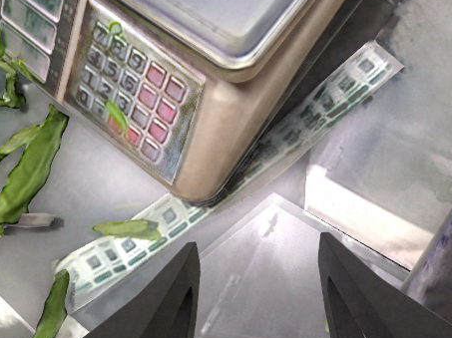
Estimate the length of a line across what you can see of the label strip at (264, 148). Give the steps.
Actual size: about 36.2 cm
Endpoints: (67, 287), (394, 58)
Apparent size = sqrt((394 - 67)^2 + (287 - 58)^2) = 399 px
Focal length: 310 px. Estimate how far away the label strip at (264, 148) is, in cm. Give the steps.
Depth = focal length * actual size / apparent size = 310 * 36.2 / 399 = 28.1 cm
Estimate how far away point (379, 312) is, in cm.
6.2
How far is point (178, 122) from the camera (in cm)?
25.0
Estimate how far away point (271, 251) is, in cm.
27.3
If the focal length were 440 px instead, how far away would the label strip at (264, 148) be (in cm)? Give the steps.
Depth = focal length * actual size / apparent size = 440 * 36.2 / 399 = 39.9 cm
